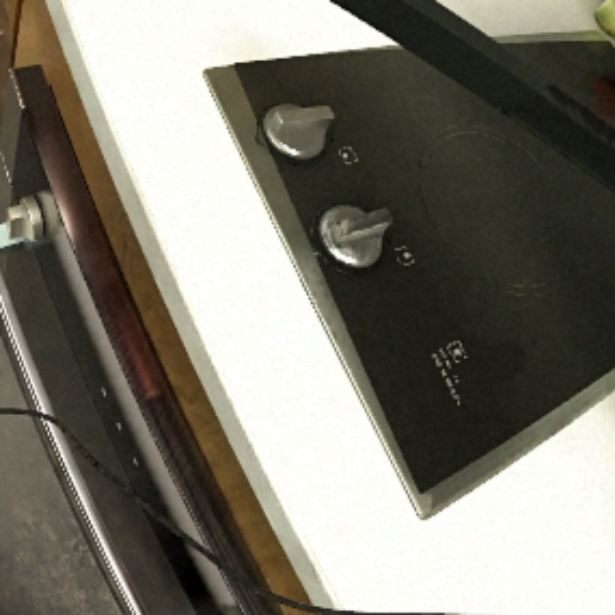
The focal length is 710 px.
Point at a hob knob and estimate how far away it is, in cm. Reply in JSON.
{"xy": [357, 234], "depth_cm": 41.0}
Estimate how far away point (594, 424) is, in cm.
45.8
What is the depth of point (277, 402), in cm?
36.5
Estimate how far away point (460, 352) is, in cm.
42.8
